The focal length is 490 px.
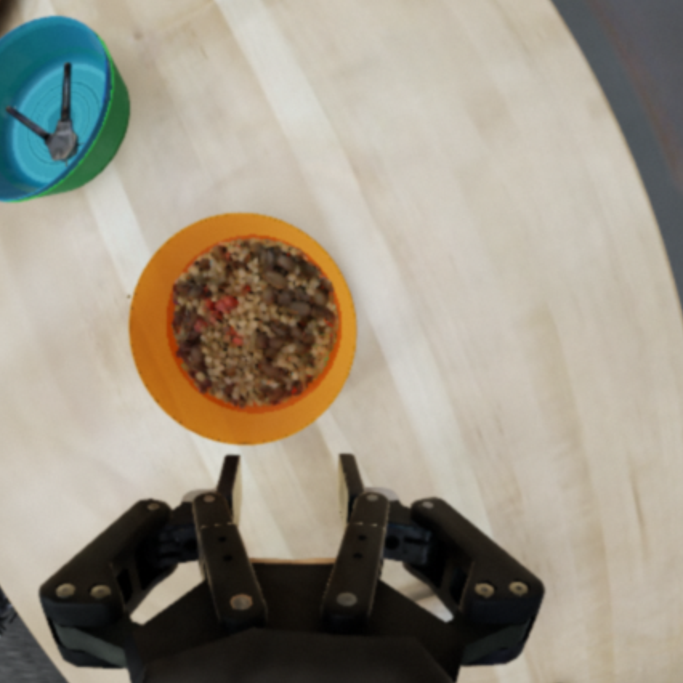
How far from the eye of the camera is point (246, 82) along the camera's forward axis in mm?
266

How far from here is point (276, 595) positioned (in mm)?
113

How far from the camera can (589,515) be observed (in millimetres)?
294

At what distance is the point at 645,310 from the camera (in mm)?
275

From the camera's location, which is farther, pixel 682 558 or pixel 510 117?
pixel 682 558

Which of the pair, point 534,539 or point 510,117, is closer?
point 510,117

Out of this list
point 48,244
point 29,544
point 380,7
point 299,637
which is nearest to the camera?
point 299,637

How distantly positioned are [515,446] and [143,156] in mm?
295

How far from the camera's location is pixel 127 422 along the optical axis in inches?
11.64

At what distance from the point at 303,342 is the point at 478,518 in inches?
6.36

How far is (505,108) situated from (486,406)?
0.597 feet

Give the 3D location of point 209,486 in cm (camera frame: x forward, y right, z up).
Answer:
(29.9, -8.6, -9.5)

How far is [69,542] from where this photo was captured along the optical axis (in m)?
0.311

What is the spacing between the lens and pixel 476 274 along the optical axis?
277 mm

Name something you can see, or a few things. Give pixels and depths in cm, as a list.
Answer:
- orange bowl (207,412): 26.5 cm
- blue green bowl (10,149): 26.2 cm

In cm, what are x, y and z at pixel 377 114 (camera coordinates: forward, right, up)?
(26.7, 2.4, 13.4)

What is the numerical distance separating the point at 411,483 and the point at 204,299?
16.8 cm

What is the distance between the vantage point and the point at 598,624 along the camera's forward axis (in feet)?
1.002
